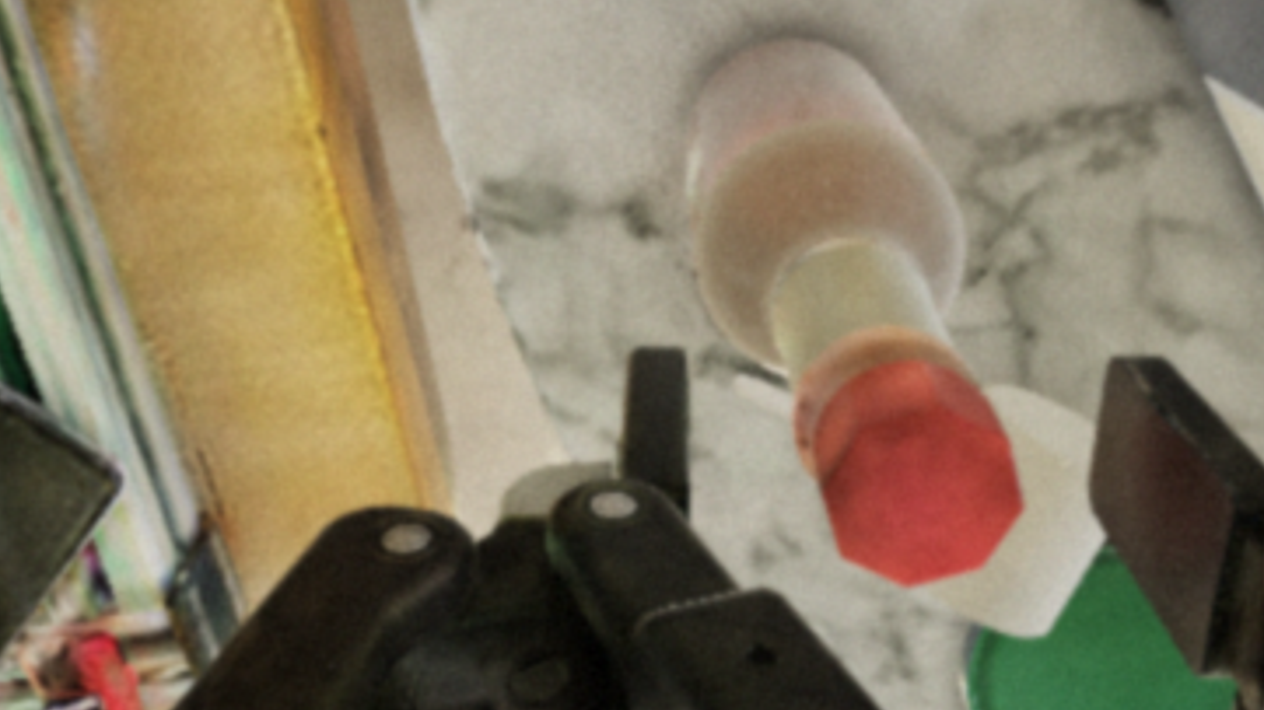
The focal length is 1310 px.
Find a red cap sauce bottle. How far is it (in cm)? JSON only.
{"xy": [821, 274], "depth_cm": 20.1}
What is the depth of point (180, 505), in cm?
38.4
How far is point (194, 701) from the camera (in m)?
0.094
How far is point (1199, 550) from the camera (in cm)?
13.6
